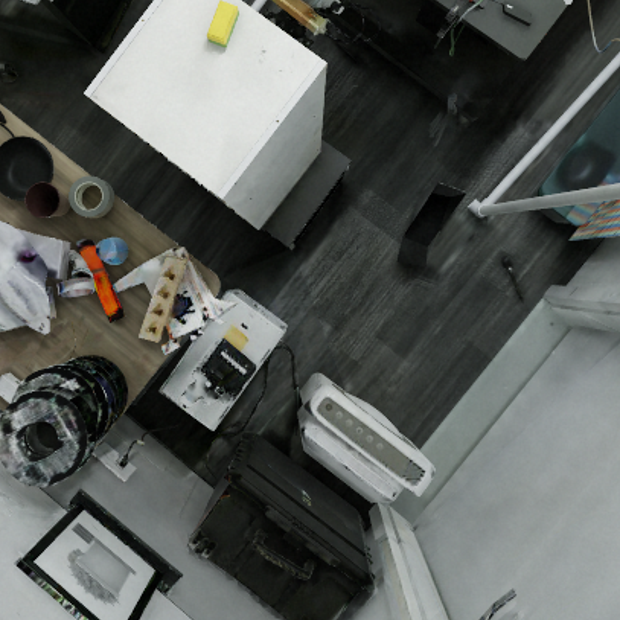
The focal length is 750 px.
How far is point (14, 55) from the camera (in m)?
2.803
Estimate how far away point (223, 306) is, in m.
1.964
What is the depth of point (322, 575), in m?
2.065
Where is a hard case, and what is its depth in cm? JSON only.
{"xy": [306, 565], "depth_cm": 202.5}
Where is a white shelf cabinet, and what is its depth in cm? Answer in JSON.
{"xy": [242, 128], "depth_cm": 130.1}
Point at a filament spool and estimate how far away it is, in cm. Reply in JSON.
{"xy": [51, 402], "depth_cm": 158.5}
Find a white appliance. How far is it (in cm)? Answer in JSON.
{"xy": [367, 469], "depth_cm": 218.5}
